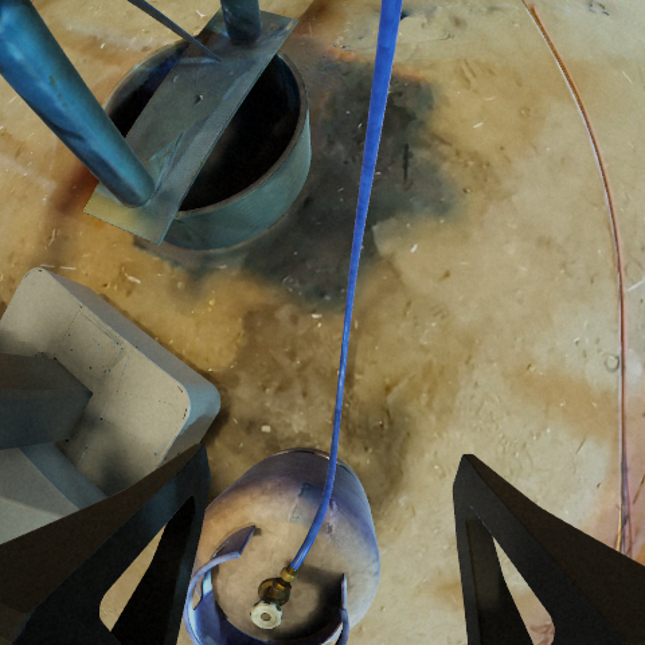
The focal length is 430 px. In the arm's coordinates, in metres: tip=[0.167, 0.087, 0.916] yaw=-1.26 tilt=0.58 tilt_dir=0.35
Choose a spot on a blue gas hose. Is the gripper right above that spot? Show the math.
Blue gas hose: pixel (386, 27)
Spot straight below the gripper: (345, 393)
Error right in the picture: about 0.016 m
Error up in the picture: about 0.225 m
Picture right, in the arm's axes = (cos(yaw), sin(yaw)) = (cos(-1.26), sin(-1.26)) = (0.306, -0.952)
Picture up, in the arm's axes = (-sin(yaw), cos(yaw)) = (0.952, 0.306)
Move = error right * picture right + error up * picture up = 0.016 * (0.306, -0.952) + 0.225 * (0.952, 0.306) = (0.219, 0.054) m
Goal = tip + move = (0.167, 0.087) + (0.219, 0.054) = (0.386, 0.141) m
Distance to move = sqrt(0.219^2 + 0.054^2) = 0.226 m
Lined up (within 0.02 m)? 0.226 >= 0.02, so no
